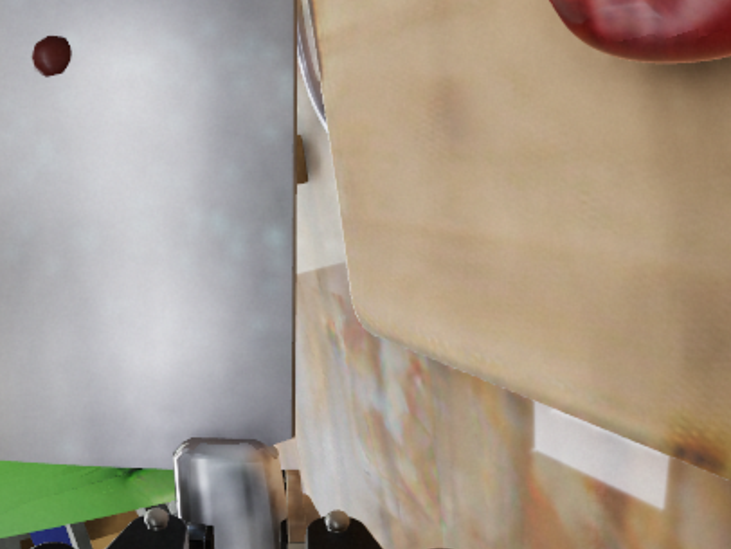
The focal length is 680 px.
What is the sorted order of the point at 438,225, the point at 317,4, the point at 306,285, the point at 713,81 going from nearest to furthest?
1. the point at 713,81
2. the point at 438,225
3. the point at 317,4
4. the point at 306,285

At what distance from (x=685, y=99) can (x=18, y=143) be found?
0.436 ft

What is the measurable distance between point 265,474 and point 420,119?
0.104m

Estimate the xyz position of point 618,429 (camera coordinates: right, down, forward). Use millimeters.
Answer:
(59, 35, 147)

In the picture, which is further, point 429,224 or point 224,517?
point 429,224

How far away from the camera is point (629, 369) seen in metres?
0.142

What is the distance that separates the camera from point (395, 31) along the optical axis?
184mm

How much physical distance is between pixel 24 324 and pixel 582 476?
0.153 metres

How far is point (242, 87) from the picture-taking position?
0.130 meters

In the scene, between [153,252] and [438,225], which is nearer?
[153,252]

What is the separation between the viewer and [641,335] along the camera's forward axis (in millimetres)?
137

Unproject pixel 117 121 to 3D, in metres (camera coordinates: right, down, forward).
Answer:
(-0.050, -0.032, 0.129)

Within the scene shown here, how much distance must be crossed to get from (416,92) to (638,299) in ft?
0.278

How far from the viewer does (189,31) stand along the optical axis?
12.8 cm

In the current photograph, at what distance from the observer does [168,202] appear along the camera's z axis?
0.132 m

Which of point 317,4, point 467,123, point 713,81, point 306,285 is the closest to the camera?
point 713,81

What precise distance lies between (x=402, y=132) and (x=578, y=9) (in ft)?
0.296

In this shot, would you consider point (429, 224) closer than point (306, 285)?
Yes

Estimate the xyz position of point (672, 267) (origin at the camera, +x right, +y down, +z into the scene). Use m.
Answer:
(0.061, -0.002, 0.127)

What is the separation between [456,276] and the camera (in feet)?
0.621

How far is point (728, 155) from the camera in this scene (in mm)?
110

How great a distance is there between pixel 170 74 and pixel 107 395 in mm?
69

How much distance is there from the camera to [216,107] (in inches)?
5.14
